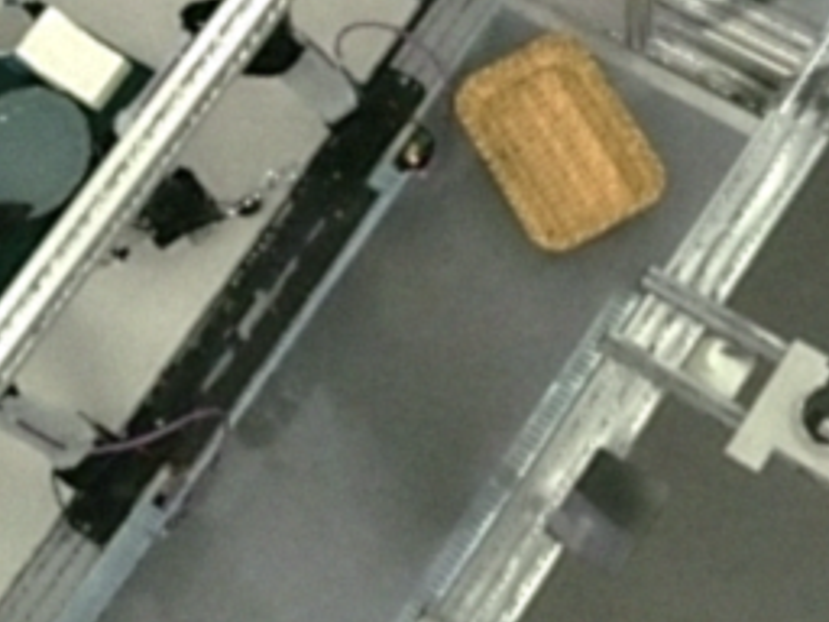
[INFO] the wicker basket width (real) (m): 0.20
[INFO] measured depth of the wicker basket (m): 1.87
